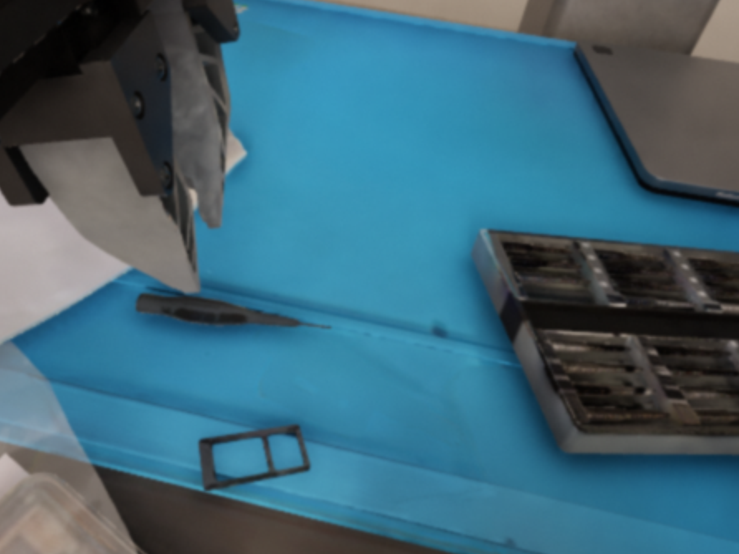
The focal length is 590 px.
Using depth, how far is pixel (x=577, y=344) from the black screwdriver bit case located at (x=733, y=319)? The distance is about 6.8 centimetres.
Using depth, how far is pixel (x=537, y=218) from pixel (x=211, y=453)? The distance is about 18.1 centimetres.
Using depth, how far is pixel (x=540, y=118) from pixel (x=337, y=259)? The distance is about 17.9 centimetres.
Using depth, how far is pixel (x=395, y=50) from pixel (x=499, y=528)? The distance is about 30.0 centimetres.
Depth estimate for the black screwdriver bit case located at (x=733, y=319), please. 24.0 centimetres.
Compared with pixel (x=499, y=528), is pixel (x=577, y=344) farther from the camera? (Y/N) Y
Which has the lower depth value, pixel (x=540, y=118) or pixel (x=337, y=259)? Pixel (x=337, y=259), it seems.
